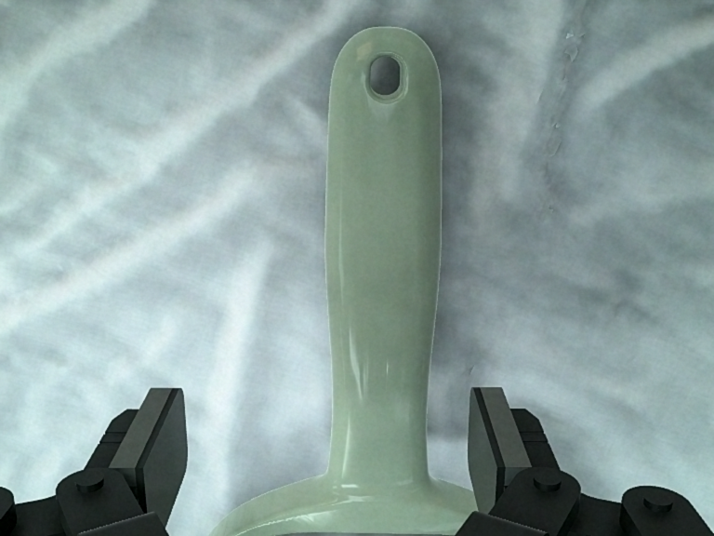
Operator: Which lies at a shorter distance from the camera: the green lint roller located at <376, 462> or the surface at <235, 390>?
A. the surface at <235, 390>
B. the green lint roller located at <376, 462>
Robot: B
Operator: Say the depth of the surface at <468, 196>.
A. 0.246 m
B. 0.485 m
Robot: A
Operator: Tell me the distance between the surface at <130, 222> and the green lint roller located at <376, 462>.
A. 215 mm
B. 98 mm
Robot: B
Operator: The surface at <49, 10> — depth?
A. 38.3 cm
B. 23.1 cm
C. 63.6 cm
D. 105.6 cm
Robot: B
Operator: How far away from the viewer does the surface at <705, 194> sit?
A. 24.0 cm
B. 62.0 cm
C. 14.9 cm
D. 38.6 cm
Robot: A
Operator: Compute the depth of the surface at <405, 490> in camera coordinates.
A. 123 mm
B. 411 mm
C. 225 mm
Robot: C
